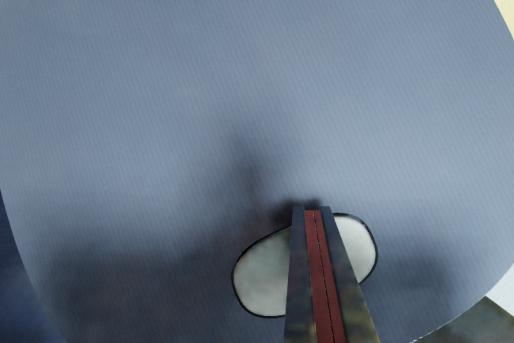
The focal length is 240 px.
Input: my fingertips and the spot at pixel [23, 127], less than 20 cm apart? (yes/no)
Output: yes
Input: my fingertips and the spot at pixel [290, 40], less than 20 cm apart? (yes/no)
Output: yes
Input: my fingertips and the spot at pixel [409, 171], less than 8 cm apart? (yes/no)
Output: yes
